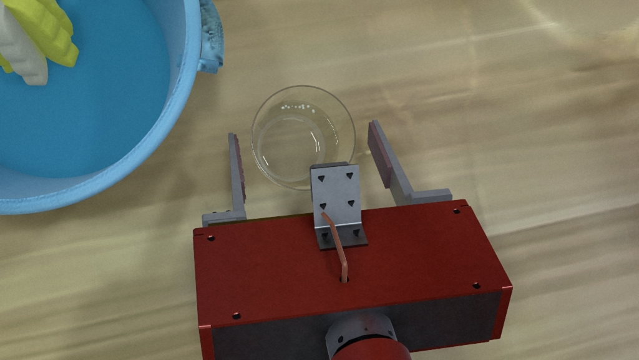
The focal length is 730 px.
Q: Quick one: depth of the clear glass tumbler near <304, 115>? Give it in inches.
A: 22.0 in
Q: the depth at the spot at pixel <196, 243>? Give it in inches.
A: 15.8 in
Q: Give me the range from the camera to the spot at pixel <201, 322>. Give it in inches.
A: 14.0 in
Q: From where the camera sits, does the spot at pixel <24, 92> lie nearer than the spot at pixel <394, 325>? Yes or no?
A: No
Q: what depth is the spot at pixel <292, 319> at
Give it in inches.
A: 14.2 in
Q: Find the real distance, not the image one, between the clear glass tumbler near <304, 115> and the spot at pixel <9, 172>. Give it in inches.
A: 8.5 in
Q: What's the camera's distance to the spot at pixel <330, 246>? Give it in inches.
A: 15.6 in
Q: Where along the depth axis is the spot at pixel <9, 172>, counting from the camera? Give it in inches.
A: 19.7 in
